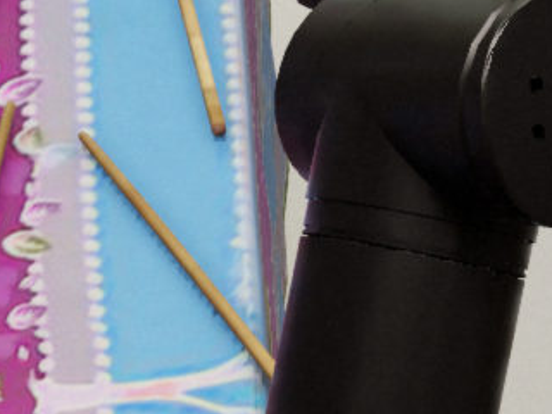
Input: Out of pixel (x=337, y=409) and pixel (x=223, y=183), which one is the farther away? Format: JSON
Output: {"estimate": "pixel (x=223, y=183)"}
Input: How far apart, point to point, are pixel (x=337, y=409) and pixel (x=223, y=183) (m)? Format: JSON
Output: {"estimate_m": 0.4}
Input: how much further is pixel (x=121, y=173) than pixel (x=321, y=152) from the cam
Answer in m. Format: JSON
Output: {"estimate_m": 0.4}
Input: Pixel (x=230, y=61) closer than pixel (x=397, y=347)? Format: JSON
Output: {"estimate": false}
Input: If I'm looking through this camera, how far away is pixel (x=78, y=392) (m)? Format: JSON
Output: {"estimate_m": 1.5}
